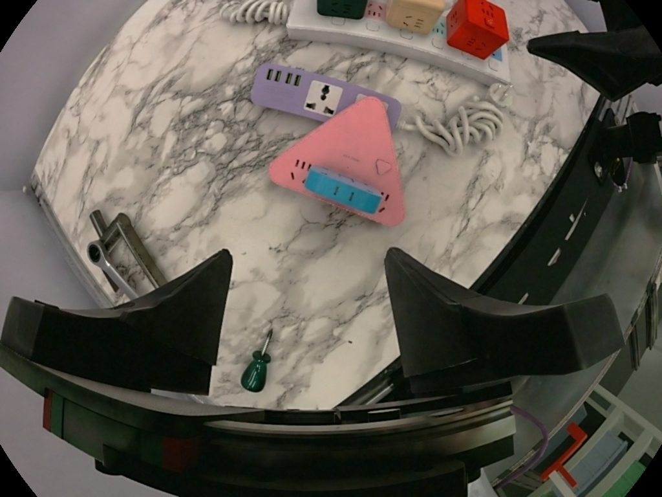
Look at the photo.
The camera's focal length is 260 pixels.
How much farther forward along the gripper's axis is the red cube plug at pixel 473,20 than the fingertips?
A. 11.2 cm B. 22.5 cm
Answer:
B
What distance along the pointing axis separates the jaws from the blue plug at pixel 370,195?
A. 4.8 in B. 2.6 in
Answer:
B
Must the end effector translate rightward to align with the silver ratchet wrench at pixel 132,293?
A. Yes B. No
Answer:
B
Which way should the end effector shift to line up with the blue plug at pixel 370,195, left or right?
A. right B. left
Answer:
A
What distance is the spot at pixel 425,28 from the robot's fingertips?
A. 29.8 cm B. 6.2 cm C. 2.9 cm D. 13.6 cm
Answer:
A
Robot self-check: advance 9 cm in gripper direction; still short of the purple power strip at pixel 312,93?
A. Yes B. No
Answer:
A
